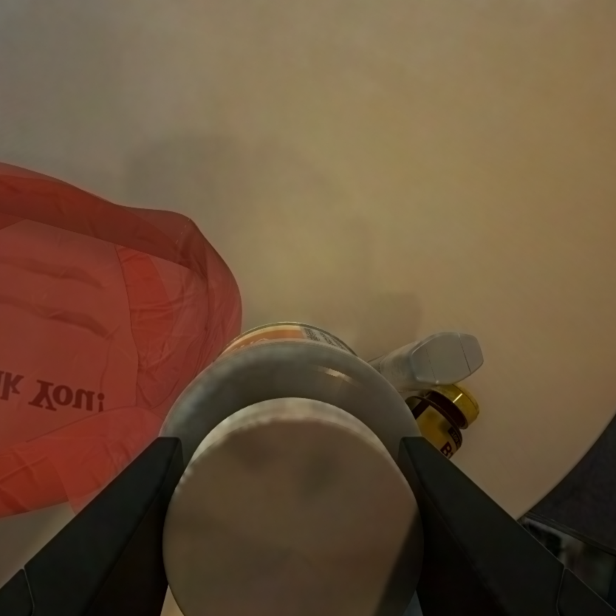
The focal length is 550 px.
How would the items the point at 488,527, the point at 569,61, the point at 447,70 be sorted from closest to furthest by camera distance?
the point at 488,527 → the point at 447,70 → the point at 569,61

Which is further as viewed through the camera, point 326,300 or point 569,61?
point 569,61

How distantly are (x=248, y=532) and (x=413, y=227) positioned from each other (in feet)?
1.339

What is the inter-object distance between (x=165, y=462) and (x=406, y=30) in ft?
1.700

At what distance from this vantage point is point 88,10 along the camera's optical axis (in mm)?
441

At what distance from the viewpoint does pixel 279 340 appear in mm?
112

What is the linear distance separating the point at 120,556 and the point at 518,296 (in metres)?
0.455

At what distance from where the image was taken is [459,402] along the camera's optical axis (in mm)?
391

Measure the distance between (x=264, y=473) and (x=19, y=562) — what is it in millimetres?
345

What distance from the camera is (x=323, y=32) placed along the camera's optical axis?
489 millimetres

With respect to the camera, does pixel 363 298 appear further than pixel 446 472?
Yes

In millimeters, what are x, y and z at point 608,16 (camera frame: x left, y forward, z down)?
(-303, 573, -293)

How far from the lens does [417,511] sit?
0.083m

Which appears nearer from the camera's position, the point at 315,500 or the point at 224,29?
the point at 315,500

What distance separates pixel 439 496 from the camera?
8.0 centimetres

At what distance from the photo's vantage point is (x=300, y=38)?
1.580ft

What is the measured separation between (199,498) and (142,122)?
40.6 cm

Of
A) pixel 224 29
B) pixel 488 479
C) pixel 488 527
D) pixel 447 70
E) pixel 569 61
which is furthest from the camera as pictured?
pixel 569 61

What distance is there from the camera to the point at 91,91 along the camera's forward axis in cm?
42.6

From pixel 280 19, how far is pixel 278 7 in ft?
0.039

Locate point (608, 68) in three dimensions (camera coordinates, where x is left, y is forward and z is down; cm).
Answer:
(-29.4, 55.7, -23.5)

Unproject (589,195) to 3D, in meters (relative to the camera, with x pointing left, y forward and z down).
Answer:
(-0.256, 0.516, -0.102)

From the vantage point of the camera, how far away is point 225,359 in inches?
4.29
